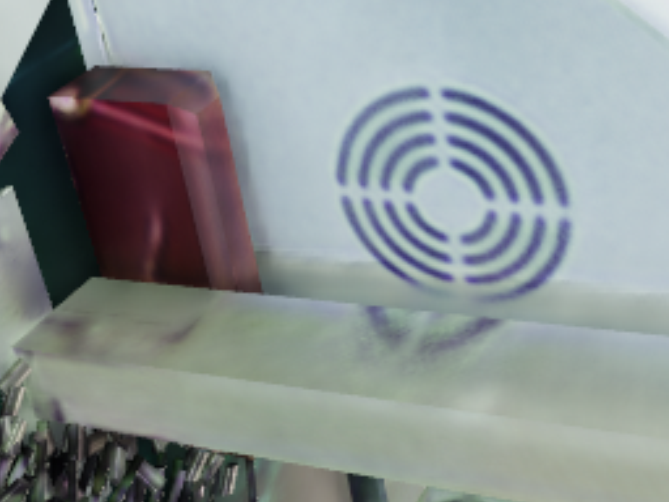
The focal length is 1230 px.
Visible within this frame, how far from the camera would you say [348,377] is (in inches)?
16.22

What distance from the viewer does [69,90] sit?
1.542 feet

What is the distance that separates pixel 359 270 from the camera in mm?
493

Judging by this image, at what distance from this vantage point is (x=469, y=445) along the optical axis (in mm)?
392

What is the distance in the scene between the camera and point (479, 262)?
46.2 centimetres

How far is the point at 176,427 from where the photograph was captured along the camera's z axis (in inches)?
17.71

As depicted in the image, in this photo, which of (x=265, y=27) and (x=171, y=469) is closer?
(x=265, y=27)

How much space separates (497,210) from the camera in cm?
44.5

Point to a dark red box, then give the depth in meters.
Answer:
(168, 215), 0.470 meters

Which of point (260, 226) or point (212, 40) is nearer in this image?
point (212, 40)

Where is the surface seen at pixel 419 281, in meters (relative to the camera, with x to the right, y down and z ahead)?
(0.033, 0.012, 0.481)

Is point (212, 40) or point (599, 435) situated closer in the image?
point (599, 435)

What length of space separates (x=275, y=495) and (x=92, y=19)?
11.78 inches

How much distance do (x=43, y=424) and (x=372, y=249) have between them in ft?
0.466

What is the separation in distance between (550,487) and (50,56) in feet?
0.818

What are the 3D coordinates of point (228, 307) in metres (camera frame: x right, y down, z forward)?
(-0.040, 0.021, 0.466)

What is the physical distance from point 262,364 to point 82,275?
0.382 ft

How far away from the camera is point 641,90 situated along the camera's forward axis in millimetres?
393
